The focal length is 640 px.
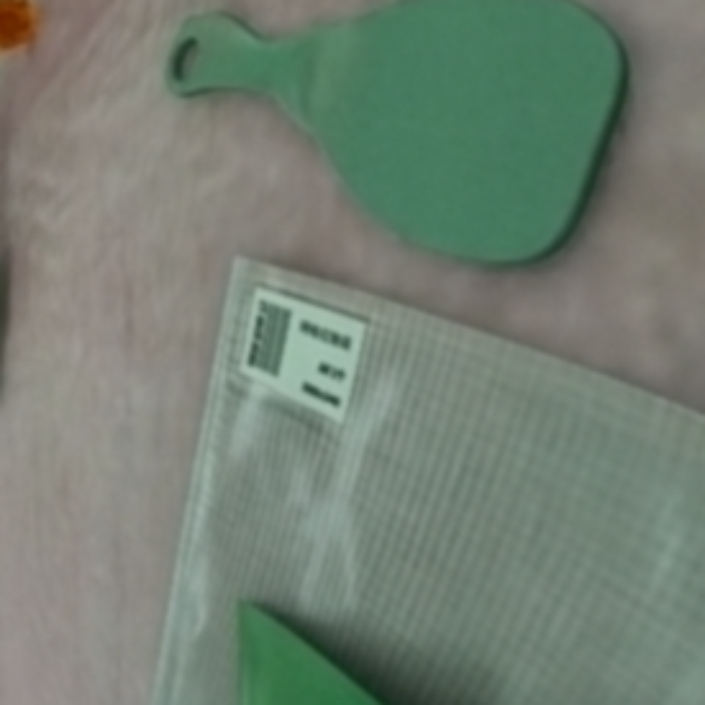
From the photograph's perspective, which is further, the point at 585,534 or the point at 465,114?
the point at 465,114

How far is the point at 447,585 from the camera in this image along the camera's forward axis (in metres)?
0.126

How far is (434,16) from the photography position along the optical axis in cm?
13.3

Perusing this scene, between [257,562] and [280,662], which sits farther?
[257,562]

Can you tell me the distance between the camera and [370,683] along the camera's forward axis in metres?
0.137

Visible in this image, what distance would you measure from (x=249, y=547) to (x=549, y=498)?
0.095 meters

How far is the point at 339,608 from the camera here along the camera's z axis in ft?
0.481

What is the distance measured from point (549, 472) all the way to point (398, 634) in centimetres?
5.1

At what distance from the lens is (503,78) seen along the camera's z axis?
4.74 inches

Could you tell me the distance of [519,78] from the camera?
11.8 centimetres

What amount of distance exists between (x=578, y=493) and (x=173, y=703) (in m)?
0.168

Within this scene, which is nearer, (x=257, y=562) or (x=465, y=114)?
(x=465, y=114)

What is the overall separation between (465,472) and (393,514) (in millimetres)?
22

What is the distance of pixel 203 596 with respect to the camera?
0.185 m

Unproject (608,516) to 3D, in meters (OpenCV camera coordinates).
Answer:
(0.045, 0.026, 0.103)

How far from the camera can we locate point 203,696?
0.180 m

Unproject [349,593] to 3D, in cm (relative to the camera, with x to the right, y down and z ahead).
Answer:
(0.1, 5.6, 14.4)
